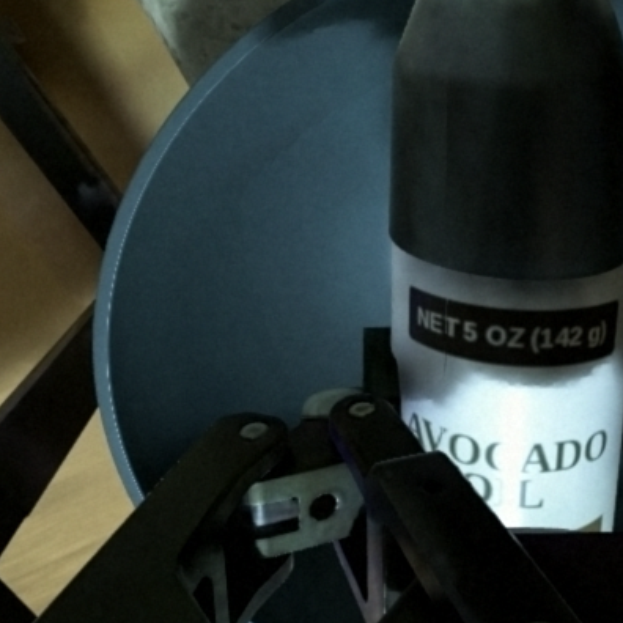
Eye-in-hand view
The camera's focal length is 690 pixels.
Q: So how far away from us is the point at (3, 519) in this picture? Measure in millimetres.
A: 709 millimetres.
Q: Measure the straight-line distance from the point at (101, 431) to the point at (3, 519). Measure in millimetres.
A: 746 millimetres.
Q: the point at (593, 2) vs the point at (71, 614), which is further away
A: The point at (593, 2).
